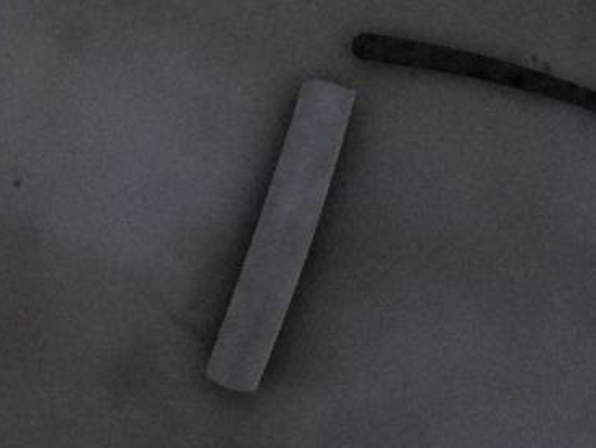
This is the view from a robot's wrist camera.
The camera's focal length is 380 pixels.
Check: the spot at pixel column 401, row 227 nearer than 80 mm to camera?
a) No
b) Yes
a)
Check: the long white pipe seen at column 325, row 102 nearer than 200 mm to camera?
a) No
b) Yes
b)
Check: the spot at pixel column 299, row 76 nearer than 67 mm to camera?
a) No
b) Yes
a)
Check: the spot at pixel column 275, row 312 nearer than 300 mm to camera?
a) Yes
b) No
a)
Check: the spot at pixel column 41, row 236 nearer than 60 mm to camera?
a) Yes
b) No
b)
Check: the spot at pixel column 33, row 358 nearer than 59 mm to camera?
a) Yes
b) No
b)
